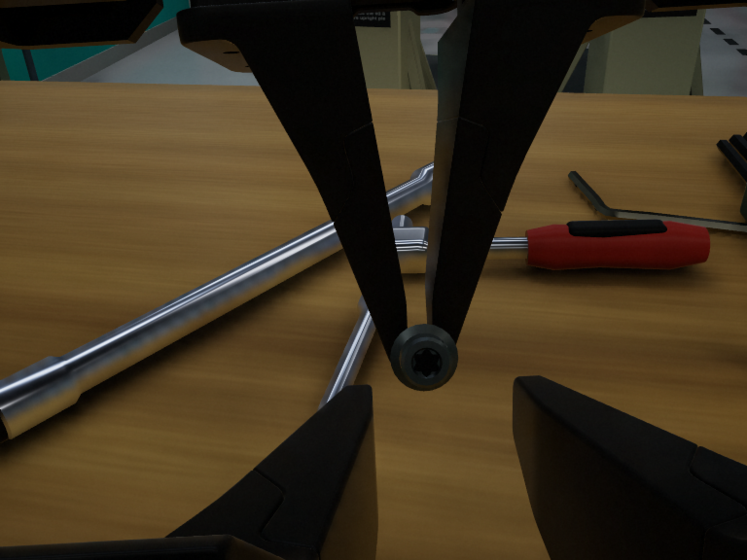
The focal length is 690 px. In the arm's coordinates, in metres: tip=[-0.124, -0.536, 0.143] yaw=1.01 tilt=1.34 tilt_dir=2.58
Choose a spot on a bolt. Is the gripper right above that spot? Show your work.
Bolt: at (436, 356)
Where the gripper would land: below the image
Error right in the image ~ 0.001 m
Error up in the image ~ 0.019 m
Image right, in the arm's axes = (cos(yaw), sin(yaw)) = (cos(1.01), sin(1.01)) = (0.532, 0.847)
Image up, in the arm's axes = (-sin(yaw), cos(yaw)) = (-0.847, 0.532)
Move = error right * image right + error up * image up = 0.001 * (0.532, 0.847) + 0.019 * (-0.847, 0.532) = (-0.016, 0.011) m
Goal = tip + move = (-0.124, -0.536) + (-0.016, 0.011) = (-0.140, -0.525) m
Distance to move = sqrt((-0.016)**2 + 0.011**2) = 0.019 m
Lined up (within 0.02 m)? 0.019 < 0.02, so yes
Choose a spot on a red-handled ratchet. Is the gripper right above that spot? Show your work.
Red-handled ratchet: at (569, 238)
Where the gripper would land: below the image
Error right in the image ~ 0.078 m
Error up in the image ~ 0.184 m
Image right, in the arm's axes = (cos(yaw), sin(yaw)) = (cos(1.01), sin(1.01)) = (0.532, 0.847)
Image up, in the arm's axes = (-sin(yaw), cos(yaw)) = (-0.847, 0.532)
Move = error right * image right + error up * image up = 0.078 * (0.532, 0.847) + 0.184 * (-0.847, 0.532) = (-0.114, 0.164) m
Goal = tip + move = (-0.124, -0.536) + (-0.114, 0.164) = (-0.238, -0.372) m
Distance to move = sqrt((-0.114)**2 + 0.164**2) = 0.200 m
Lined up (within 0.02 m)? 0.200 >= 0.02, so no
